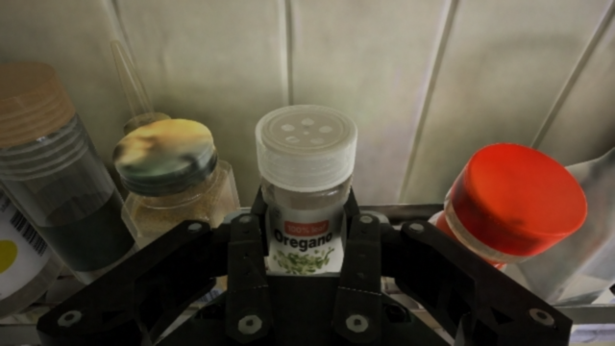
the spot at pixel 219,30 depth ... 16.6 centimeters
depth reading for the container at 284,156 ... 12.2 centimeters
the spot at pixel 219,54 distance from lens ... 17.4 centimeters
camera range to the spot at pixel 560,44 ... 17.7 centimeters
spatial distance the spot at pixel 553,343 to the container at 284,156 ... 9.4 centimeters
depth offset the spot at pixel 452,283 relative to the spot at pixel 553,343 ... 2.7 centimeters
depth reading for the spot at pixel 289,47 ... 17.4 centimeters
